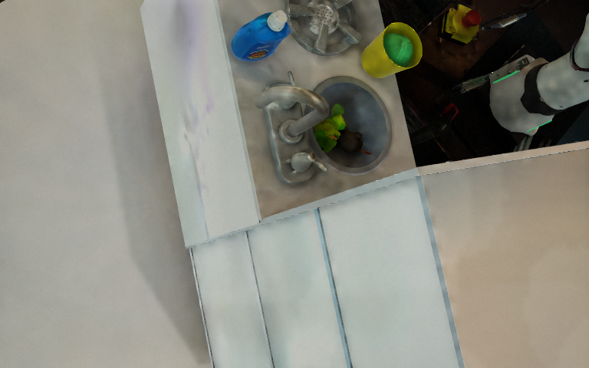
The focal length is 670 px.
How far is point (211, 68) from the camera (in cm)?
108.8
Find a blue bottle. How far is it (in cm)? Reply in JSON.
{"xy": [259, 35], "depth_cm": 94.7}
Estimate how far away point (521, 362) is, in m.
0.679
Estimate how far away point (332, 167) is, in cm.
106.4
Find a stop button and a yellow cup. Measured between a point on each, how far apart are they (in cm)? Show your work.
Stop button: at (454, 31), depth ≈ 162.3 cm
Yellow cup: at (374, 67), depth ≈ 109.4 cm
Offset across the image ≈ 31.1 cm
Depth offset = 162.3 - 109.4 = 52.9 cm
Straight-line distance = √(offset across the image² + depth offset²) = √(31.1² + 52.9²) = 61.4 cm
